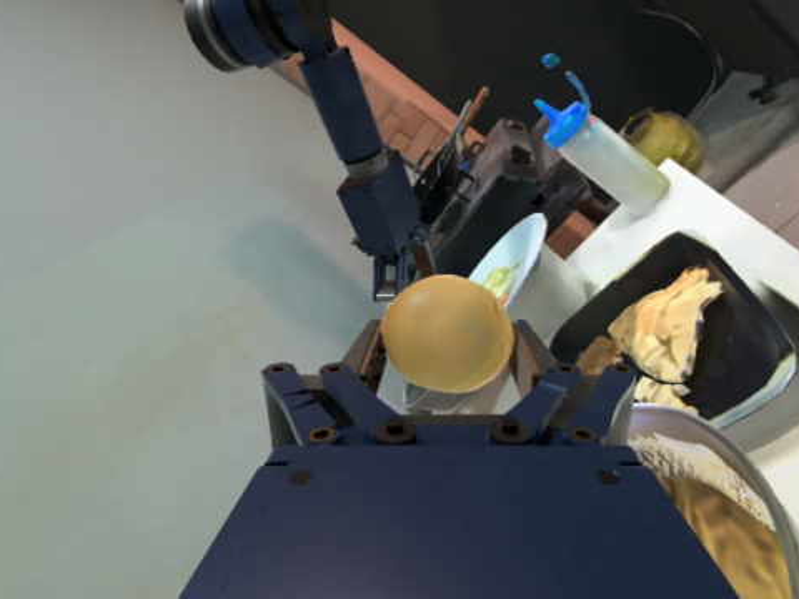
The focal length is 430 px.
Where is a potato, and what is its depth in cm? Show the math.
Pixel: (465, 355)
Endpoints: (387, 354), (507, 314)
Span in pixels = sqrt((507 - 387)^2 + (354 - 314)^2) = 126 px
Real span: about 5.4 cm
Depth = focal length * real span / span in pixels = 430 * 5.4 / 126 = 18.4 cm
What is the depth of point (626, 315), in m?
0.476
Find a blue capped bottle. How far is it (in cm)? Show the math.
Pixel: (613, 162)
Endpoints: (576, 133), (658, 203)
Span in pixels = sqrt((658 - 576)^2 + (203 - 133)^2) = 108 px
Real span: about 14.7 cm
Depth = focal length * real span / span in pixels = 430 * 14.7 / 108 = 58.5 cm
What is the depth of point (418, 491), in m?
0.082
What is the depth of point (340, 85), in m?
0.372
